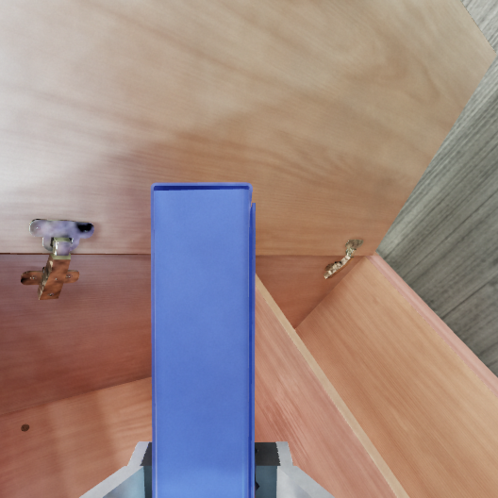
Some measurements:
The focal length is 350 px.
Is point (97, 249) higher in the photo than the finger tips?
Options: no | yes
yes
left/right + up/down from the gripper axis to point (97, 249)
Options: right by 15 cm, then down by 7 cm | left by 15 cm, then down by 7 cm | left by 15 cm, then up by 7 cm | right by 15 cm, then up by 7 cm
left by 15 cm, then up by 7 cm
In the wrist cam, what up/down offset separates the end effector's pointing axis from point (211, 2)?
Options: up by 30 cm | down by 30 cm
up by 30 cm
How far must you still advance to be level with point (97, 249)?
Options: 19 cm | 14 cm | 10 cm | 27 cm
27 cm
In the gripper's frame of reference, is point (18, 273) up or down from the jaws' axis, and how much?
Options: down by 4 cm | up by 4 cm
up by 4 cm
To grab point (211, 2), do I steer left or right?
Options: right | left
left
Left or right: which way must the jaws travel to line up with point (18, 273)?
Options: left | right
left
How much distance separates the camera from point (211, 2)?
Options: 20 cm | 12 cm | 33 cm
33 cm
